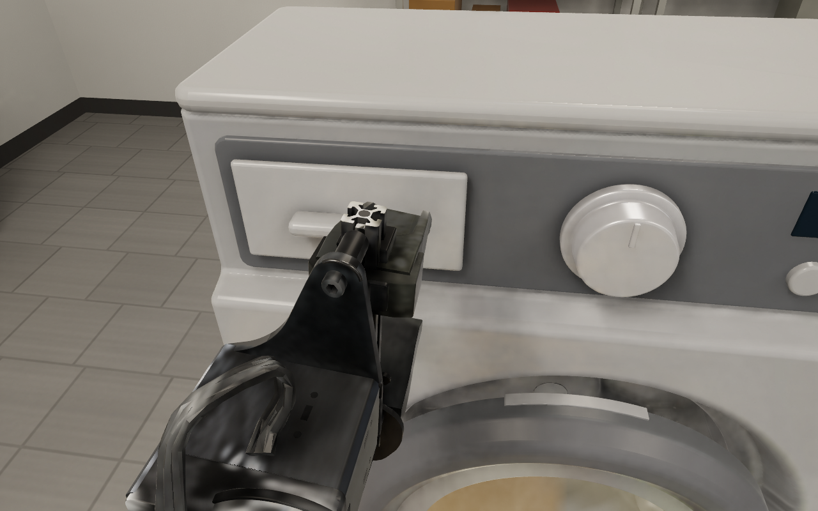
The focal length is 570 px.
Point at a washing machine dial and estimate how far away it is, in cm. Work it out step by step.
Location: (638, 249)
Edge pixels: (559, 240), (685, 240)
Size in pixels = 685 - 559 = 126 px
Actual size ≈ 4.8 cm
Distance from the camera = focal length × actual size / size in pixels = 570 × 4.8 / 126 = 21.7 cm
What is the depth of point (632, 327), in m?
0.248
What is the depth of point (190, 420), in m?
0.109
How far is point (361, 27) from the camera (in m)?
0.290
